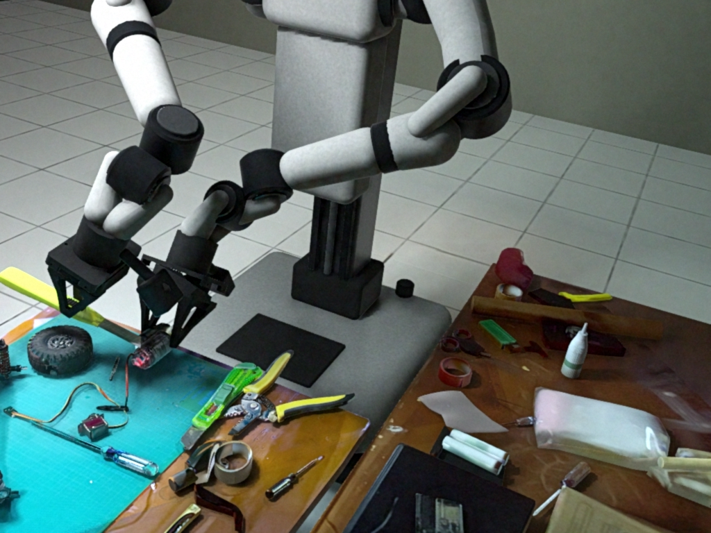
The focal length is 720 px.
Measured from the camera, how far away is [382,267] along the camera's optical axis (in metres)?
1.529

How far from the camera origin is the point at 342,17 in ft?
3.508

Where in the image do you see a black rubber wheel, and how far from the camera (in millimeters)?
[69, 354], 877 millimeters

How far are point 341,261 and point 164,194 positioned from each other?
65.7 centimetres

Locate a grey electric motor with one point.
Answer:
(157, 346)

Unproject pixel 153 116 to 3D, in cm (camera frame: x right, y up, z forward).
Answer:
(-22.5, 16.7, 80.5)

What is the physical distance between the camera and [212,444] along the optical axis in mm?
778

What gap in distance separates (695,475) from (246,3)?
3.184 feet

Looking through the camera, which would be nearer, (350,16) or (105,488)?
(105,488)

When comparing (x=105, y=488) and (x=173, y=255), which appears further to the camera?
(x=173, y=255)

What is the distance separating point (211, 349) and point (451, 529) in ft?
2.410

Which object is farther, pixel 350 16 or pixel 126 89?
pixel 350 16

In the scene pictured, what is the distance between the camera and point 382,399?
127.8 cm

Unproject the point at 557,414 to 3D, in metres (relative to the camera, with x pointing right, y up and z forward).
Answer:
(0.257, -0.188, 0.916)

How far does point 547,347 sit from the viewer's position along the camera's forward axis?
1074 mm

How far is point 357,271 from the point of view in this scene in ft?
4.828

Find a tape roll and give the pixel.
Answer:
(226, 450)

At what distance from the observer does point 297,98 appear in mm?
1192

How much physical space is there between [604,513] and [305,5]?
80.5 cm

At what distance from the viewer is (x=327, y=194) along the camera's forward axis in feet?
4.079
